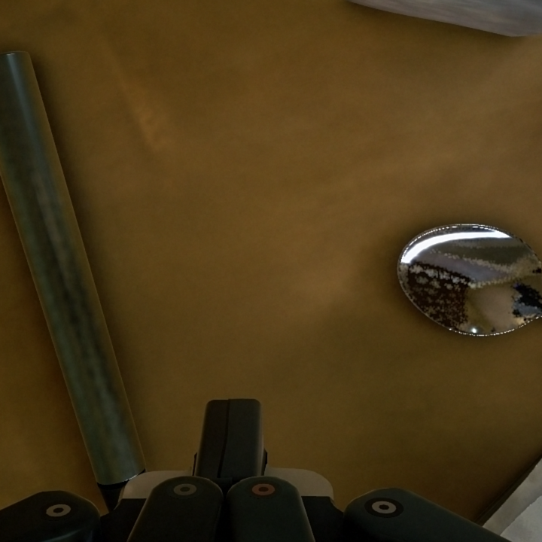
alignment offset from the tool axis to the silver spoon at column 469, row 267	0.08 metres to the right / 0.00 metres up
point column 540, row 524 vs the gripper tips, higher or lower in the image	lower
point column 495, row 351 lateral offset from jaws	0.10 metres to the right
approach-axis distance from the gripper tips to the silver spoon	0.14 metres
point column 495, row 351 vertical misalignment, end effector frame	0.03 metres down
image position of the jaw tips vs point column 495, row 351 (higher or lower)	lower
